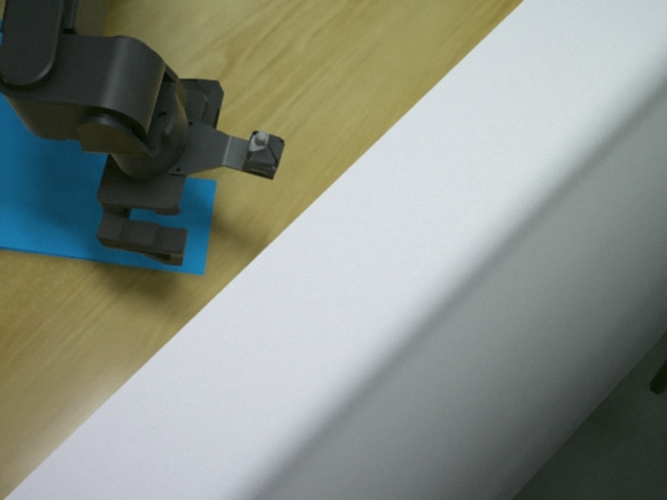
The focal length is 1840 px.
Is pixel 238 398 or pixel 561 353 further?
pixel 561 353

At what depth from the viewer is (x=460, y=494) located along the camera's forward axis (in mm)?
1066

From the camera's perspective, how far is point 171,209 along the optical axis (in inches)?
53.93

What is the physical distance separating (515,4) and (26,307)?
1.640ft

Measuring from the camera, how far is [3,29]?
1.322 metres

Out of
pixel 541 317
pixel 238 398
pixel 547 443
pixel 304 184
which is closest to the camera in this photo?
pixel 238 398

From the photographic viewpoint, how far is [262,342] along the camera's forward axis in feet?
2.043

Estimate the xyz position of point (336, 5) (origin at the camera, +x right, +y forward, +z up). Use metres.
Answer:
(0.002, 1.596, 0.213)

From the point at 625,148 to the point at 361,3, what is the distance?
957 mm

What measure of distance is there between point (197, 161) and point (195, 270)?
14.4 cm

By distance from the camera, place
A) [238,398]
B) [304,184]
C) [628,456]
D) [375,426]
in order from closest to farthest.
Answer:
[238,398] < [375,426] < [304,184] < [628,456]

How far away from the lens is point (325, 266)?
636 millimetres

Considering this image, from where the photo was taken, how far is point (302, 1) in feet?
5.238

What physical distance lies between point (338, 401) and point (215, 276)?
888 mm

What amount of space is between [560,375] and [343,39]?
608mm

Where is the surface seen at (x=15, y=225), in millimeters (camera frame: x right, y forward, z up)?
(-260, 1498, 20)

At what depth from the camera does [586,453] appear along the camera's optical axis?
222.5 cm

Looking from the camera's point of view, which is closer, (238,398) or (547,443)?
(238,398)

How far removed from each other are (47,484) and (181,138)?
0.772 metres

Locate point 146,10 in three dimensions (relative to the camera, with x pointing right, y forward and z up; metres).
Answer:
(-0.162, 1.585, 0.207)

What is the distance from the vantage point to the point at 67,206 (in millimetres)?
1508

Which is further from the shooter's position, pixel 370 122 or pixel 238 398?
pixel 370 122

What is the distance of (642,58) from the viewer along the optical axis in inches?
26.24
